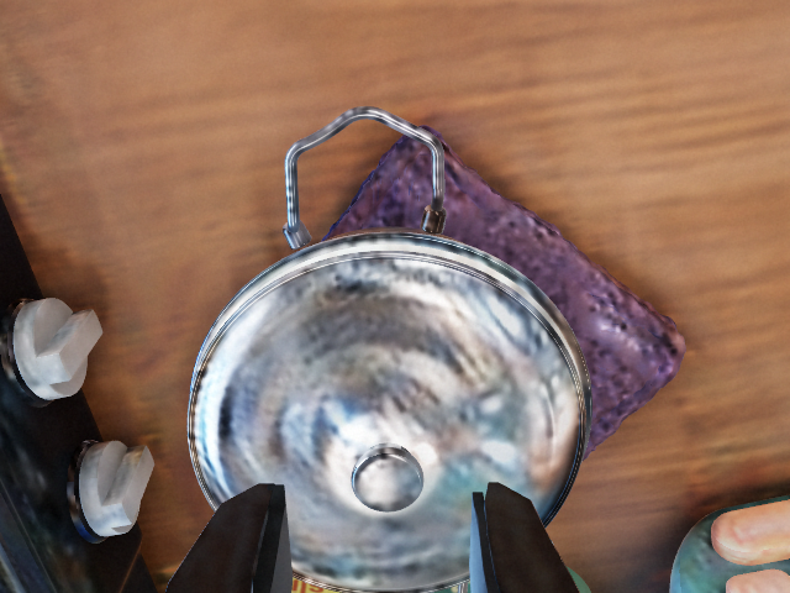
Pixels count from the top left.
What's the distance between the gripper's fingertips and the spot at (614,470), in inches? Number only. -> 4.8
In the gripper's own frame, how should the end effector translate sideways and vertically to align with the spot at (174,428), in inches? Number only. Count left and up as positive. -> [2.7, -1.2]
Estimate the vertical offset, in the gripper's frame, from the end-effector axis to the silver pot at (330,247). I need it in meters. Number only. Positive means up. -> 0.047
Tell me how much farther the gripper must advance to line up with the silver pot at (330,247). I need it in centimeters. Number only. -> 3.9
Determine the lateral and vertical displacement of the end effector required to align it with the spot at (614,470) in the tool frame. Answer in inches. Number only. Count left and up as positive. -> [-3.0, -1.8]
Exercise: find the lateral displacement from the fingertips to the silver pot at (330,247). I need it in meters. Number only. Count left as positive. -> 0.012
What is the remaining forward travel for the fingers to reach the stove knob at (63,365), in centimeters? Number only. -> 5.2
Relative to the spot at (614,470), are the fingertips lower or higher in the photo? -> Lower
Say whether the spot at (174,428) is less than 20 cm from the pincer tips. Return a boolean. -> True
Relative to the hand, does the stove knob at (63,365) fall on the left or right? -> left
